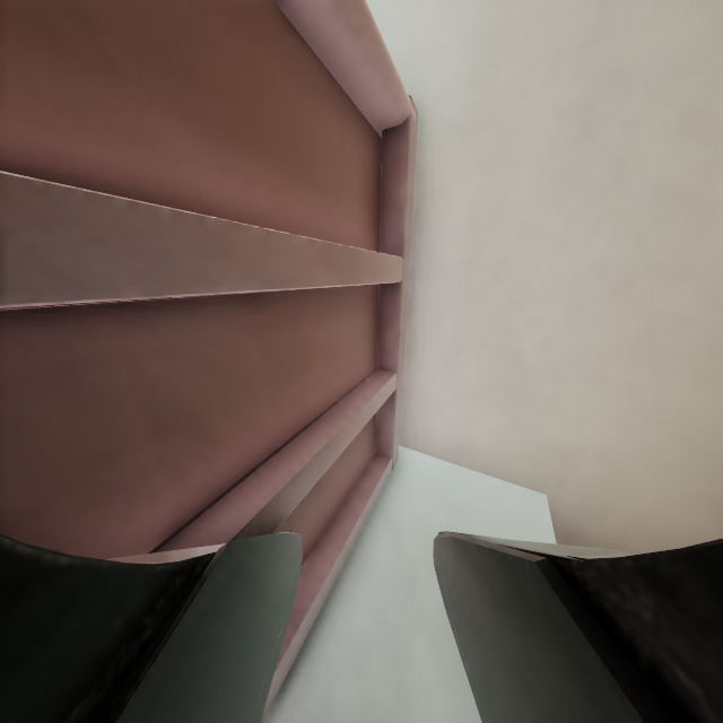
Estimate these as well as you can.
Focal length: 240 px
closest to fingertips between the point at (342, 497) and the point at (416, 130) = The point at (342, 497)
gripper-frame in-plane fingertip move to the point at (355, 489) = Left: 0.6cm, down: 4.6cm
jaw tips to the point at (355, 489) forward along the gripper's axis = 8.0cm
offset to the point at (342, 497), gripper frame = Left: 1.4cm, down: 4.6cm, forward: 7.2cm
